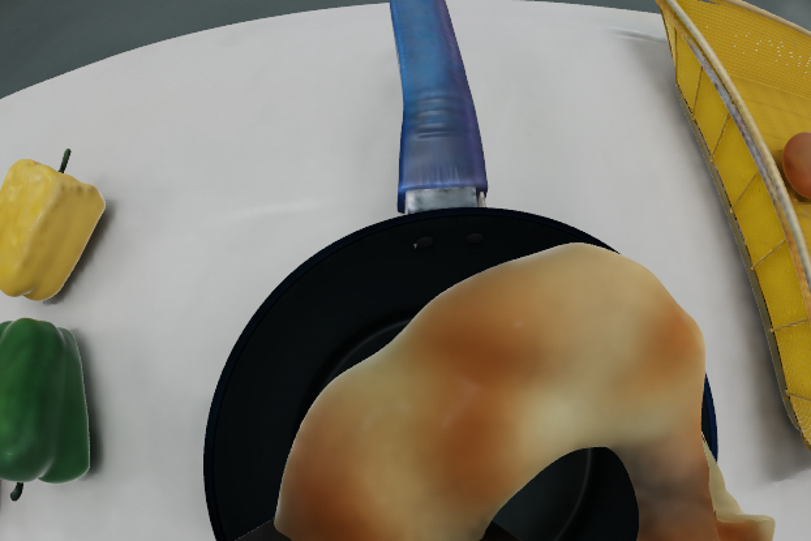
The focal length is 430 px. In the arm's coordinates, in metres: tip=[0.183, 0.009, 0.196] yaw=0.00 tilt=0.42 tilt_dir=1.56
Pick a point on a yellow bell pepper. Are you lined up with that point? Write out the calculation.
Yellow bell pepper: pixel (69, 210)
Where the gripper would land: (386, 482)
Offset right in the image ≈ -0.191 m
Offset up in the image ≈ 0.128 m
Image right, in the arm's axes = (cos(yaw), sin(yaw)) = (cos(0.00), sin(0.00)) = (1.000, 0.000)
Image up, in the arm's axes = (-sin(yaw), cos(yaw)) = (0.000, 1.000)
Move = offset right × image right + offset up × image up = -0.191 × (1.000, 0.000) + 0.128 × (0.000, 1.000) = (-0.191, 0.128) m
Target = tip + move = (0.183, 0.009) + (-0.191, 0.128) = (-0.008, 0.137) m
Length of the move = √((-0.191)² + 0.128²) = 0.230 m
Lined up (within 0.02 m)? 0.230 ≥ 0.02, so no
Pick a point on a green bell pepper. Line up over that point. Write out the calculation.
Green bell pepper: pixel (25, 423)
Where the gripper would land: (386, 482)
Offset right in the image ≈ -0.163 m
Offset up in the image ≈ 0.004 m
Image right, in the arm's axes = (cos(yaw), sin(yaw)) = (cos(0.00), sin(0.00)) = (1.000, 0.000)
Image up, in the arm's axes = (-sin(yaw), cos(yaw)) = (0.000, 1.000)
Move = offset right × image right + offset up × image up = -0.163 × (1.000, 0.000) + 0.004 × (0.000, 1.000) = (-0.163, 0.004) m
Target = tip + move = (0.183, 0.009) + (-0.163, 0.004) = (0.020, 0.013) m
Length of the move = √((-0.163)² + 0.004²) = 0.163 m
Lined up before moving (within 0.02 m)? 0.163 ≥ 0.02, so no
